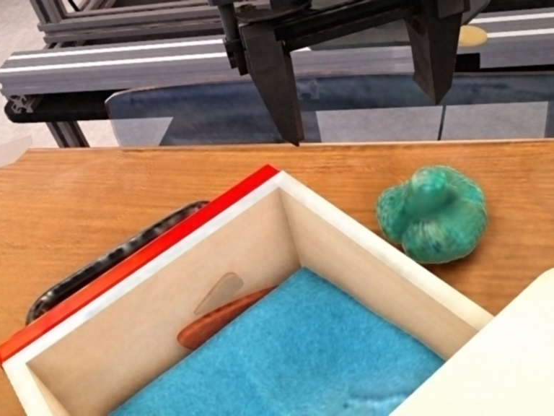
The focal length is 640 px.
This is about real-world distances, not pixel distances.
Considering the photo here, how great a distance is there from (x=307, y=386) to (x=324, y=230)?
0.056 m

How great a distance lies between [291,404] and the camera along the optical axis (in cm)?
21.8

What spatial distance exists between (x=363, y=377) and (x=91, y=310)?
9.3 cm

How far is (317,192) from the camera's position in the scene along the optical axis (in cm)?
35.1

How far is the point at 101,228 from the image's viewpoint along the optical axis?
0.365m

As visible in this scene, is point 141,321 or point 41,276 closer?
point 141,321

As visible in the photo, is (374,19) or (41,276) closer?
(374,19)

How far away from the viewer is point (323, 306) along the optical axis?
232 mm

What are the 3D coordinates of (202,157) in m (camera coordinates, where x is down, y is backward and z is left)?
(-0.032, -0.394, 0.046)

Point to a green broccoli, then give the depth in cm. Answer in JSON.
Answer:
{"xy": [425, 224], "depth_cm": 28.6}

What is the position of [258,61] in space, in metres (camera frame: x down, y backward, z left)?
(-0.056, -0.242, 0.007)

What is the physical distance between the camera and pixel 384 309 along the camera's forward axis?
21.5 centimetres

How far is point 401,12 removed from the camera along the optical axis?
25.0 centimetres

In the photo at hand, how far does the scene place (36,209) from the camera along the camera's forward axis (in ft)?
1.278

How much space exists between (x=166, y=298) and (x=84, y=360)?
34 mm

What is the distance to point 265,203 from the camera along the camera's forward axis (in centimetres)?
22.8

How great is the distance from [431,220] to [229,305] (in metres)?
0.104
